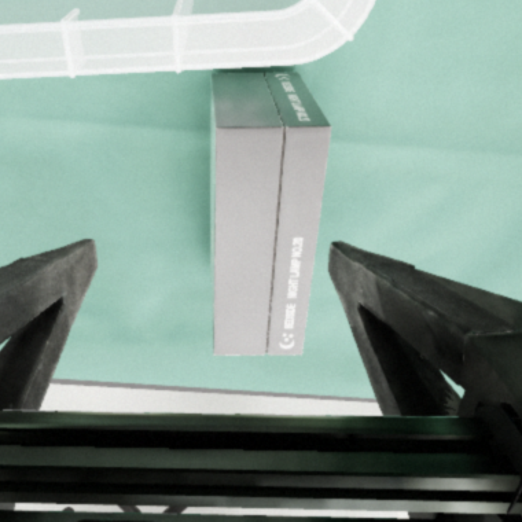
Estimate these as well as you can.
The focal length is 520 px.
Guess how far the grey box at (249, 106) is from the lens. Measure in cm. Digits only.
25.4
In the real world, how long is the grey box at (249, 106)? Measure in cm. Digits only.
16.0
